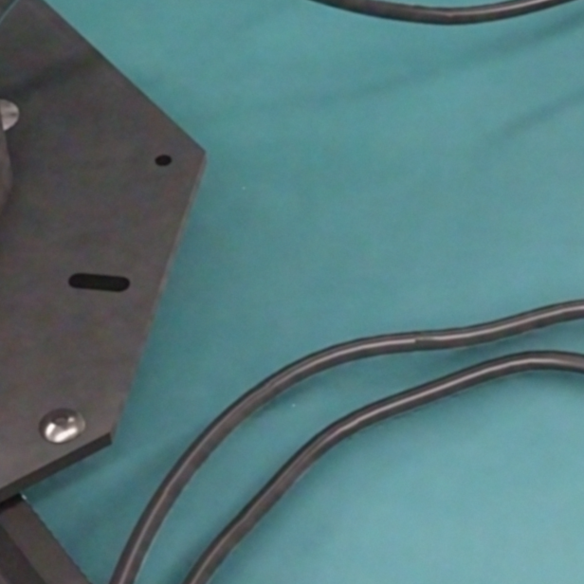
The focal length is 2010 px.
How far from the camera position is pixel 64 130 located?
44.7cm

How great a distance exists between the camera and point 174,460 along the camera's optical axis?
0.428m

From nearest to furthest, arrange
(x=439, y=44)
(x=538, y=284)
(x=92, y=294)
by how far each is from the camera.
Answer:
1. (x=92, y=294)
2. (x=538, y=284)
3. (x=439, y=44)

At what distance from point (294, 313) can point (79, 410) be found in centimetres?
8.8

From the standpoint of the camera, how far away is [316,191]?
1.607ft

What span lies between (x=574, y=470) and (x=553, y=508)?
0.012 m

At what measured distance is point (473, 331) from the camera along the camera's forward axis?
424 millimetres

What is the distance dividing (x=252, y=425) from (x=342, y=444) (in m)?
0.020

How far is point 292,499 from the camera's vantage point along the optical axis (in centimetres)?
41.8

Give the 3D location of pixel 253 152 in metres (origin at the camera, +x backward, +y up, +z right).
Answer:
(-0.502, 0.035, -0.010)

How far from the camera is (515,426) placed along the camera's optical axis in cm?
43.0

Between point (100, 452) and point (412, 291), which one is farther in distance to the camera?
point (412, 291)

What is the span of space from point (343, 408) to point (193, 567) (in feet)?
0.206

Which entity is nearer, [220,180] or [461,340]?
[461,340]

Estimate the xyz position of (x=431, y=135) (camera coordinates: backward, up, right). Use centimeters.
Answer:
(-50.3, 3.9, 3.5)

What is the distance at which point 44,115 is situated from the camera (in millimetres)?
452

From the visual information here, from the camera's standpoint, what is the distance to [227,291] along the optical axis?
1.527 ft

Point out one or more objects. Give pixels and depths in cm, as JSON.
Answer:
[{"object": "coiled black cable", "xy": [186, 472], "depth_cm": 38.6}]
